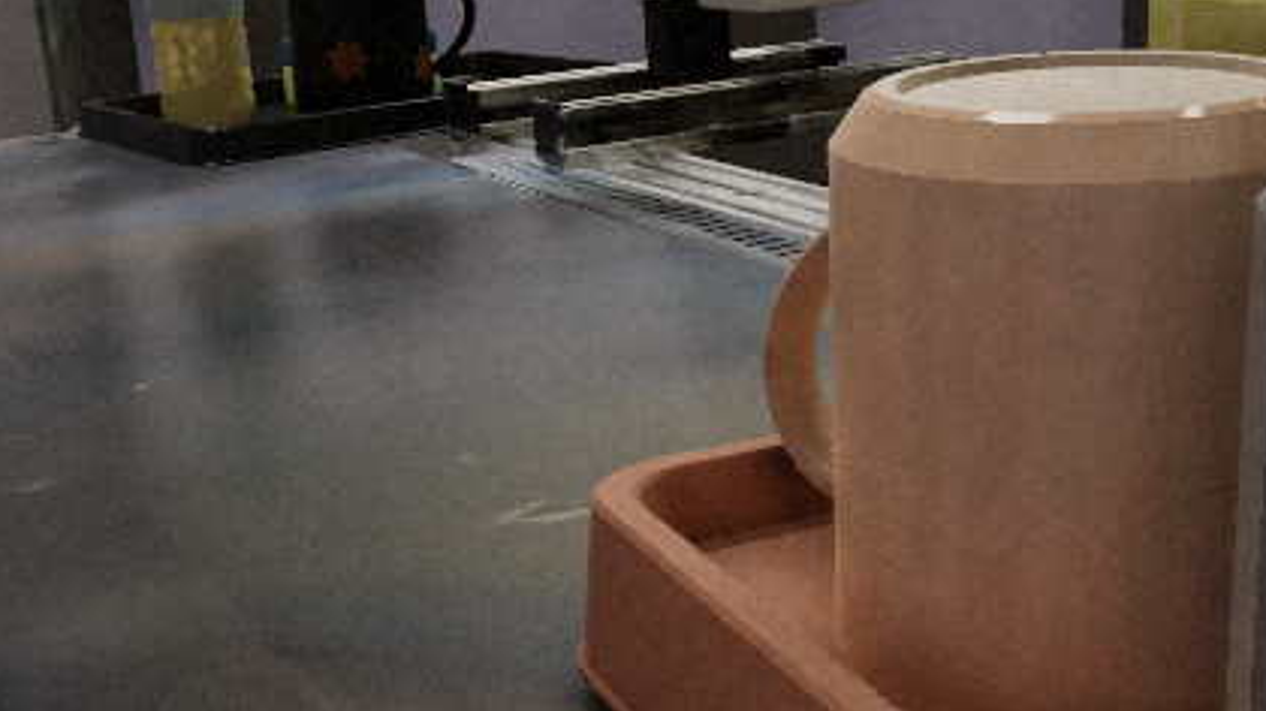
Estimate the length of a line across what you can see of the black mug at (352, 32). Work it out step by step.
Actual size ≈ 11.7 cm
Endpoints: (286, 41), (475, 18)
Size in pixels = sqrt((475 - 286)^2 + (41 - 18)^2) = 190 px
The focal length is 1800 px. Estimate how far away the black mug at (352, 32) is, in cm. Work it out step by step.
Depth = focal length * actual size / size in pixels = 1800 * 11.7 / 190 = 110.8 cm
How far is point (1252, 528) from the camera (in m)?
0.20
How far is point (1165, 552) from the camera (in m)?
0.24
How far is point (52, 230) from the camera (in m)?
0.82
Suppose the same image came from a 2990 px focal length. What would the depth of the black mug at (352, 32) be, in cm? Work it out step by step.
Depth = focal length * actual size / size in pixels = 2990 * 11.7 / 190 = 184.1 cm
